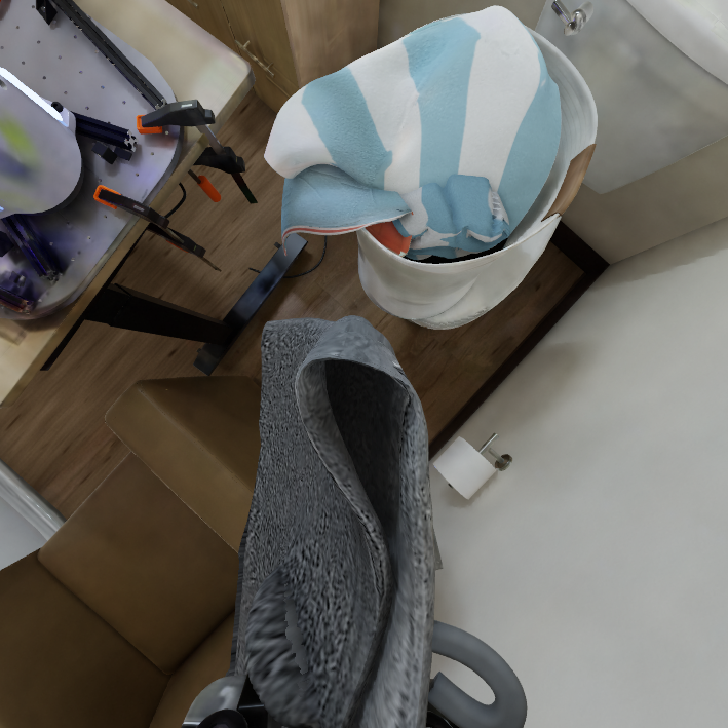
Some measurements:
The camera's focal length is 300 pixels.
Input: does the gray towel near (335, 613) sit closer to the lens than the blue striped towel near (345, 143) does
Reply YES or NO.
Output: YES
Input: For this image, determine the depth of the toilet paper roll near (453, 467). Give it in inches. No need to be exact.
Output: 30 in
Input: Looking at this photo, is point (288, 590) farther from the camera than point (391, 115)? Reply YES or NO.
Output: NO
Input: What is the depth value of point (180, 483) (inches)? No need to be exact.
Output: 22 in
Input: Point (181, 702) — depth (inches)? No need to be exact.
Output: 26 in
